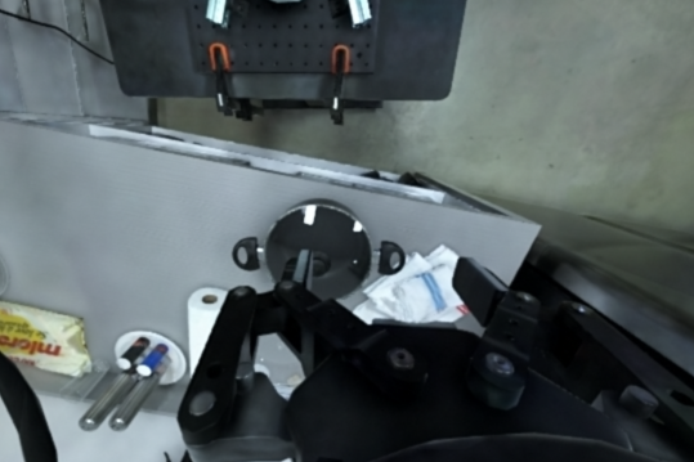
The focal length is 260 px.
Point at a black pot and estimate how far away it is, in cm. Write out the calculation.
Location: (380, 260)
Endpoints: (389, 241), (389, 275)
Apparent size = 275 - 241 = 34 px
True size ≈ 7.7 cm
Depth = focal length · true size / apparent size = 260 · 7.7 / 34 = 58.9 cm
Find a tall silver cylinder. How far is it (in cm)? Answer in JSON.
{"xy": [130, 404], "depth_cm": 70.6}
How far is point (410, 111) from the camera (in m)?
1.37
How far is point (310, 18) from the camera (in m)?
0.42
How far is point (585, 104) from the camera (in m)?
1.32
